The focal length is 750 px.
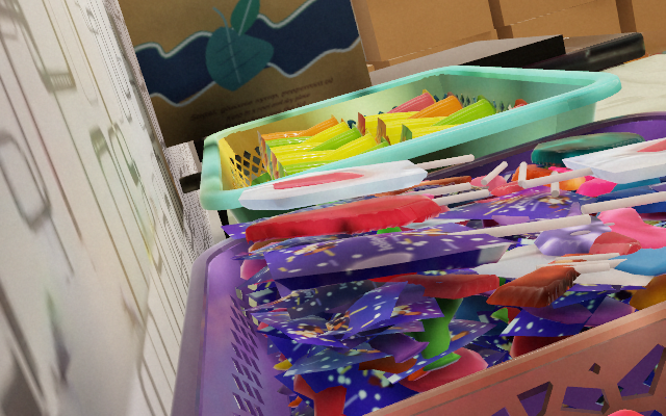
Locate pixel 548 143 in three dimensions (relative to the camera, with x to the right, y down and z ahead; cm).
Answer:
(10.2, -3.1, 35.4)

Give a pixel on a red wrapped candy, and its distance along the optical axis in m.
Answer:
(399,213), 0.259 m

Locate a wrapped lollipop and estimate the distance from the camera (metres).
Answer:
(410, 244), 0.206 metres

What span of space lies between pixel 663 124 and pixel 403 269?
235 mm

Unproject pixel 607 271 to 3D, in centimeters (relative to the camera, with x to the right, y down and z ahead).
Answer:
(7.7, 1.8, 21.1)

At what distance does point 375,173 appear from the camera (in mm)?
320

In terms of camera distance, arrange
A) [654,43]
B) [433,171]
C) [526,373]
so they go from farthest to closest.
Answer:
[654,43] > [433,171] > [526,373]

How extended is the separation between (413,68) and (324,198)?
796 millimetres

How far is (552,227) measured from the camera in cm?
21.6

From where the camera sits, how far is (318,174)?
33.4 centimetres

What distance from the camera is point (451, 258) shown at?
0.199 meters

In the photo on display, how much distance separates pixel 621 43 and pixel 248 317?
784mm

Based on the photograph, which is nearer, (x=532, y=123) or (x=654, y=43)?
(x=532, y=123)

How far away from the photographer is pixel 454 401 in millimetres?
166

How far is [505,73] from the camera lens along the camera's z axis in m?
0.539

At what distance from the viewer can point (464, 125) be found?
1.249ft

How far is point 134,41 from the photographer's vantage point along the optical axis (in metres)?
0.866

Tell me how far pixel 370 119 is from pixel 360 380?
1.242 ft

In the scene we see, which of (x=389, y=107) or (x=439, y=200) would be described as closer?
(x=439, y=200)
